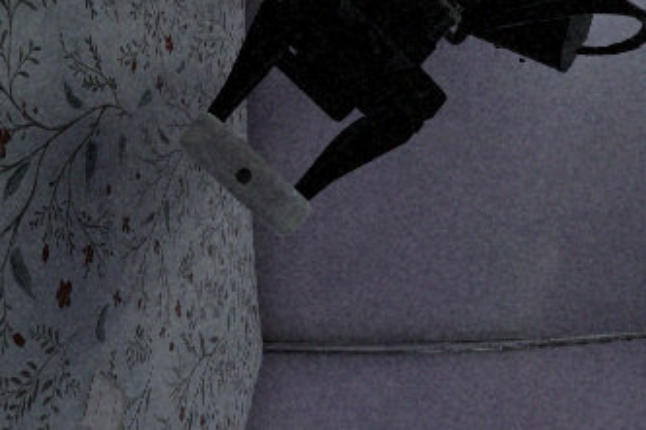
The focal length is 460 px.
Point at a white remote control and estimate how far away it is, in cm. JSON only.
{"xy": [213, 144], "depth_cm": 14.6}
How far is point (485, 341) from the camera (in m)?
0.950
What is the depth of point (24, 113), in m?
0.184
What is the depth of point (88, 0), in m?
0.227
